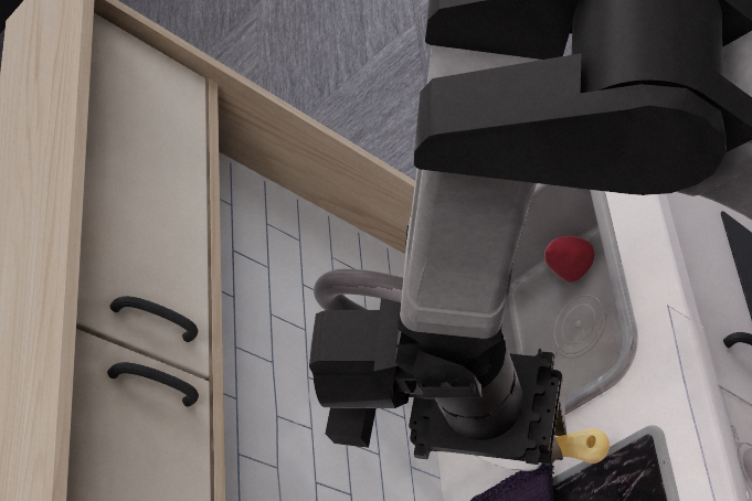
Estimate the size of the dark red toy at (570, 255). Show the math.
True span ≈ 4.3 cm
Opposite edges: (553, 272), (586, 240)
Apparent span = √((586 − 553)² + (272 − 240)²) = 46 px
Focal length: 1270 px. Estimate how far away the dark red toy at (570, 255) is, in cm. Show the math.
Distance = focal length × true span / apparent span = 1270 × 4.3 / 46 = 118.7 cm
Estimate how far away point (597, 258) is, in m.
1.175
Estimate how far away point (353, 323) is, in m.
0.781
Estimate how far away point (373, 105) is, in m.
2.618
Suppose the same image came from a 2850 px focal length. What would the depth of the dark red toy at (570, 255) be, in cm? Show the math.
Distance = focal length × true span / apparent span = 2850 × 4.3 / 46 = 266.4 cm
